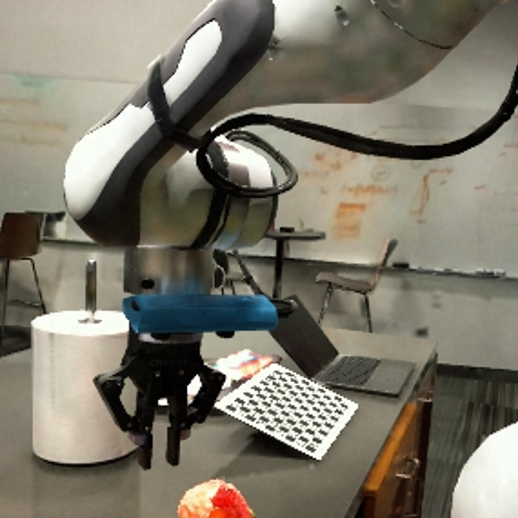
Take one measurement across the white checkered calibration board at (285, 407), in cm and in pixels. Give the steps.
Real size ~ 20.9 cm
Opposite edges: (242, 385), (339, 434)
Apparent size = sqrt((339 - 242)**2 + (434 - 385)**2) = 109 px
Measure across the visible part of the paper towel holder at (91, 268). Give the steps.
Real size ~ 10.2 cm
Opposite edges: (90, 260), (90, 323)
Apparent size = 323 - 260 = 63 px
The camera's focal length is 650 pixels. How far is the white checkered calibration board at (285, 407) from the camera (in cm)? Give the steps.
Depth = focal length * real size / apparent size = 650 * 20.9 / 109 = 124.6 cm
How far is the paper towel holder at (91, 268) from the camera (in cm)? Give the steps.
Depth = focal length * real size / apparent size = 650 * 10.2 / 63 = 105.2 cm
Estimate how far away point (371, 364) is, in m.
1.698
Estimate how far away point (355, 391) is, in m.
1.501
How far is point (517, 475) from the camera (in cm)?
32.7
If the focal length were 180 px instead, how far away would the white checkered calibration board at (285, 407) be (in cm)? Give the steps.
Depth = focal length * real size / apparent size = 180 * 20.9 / 109 = 34.5 cm
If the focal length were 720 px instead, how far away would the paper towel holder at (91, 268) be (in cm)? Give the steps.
Depth = focal length * real size / apparent size = 720 * 10.2 / 63 = 116.6 cm
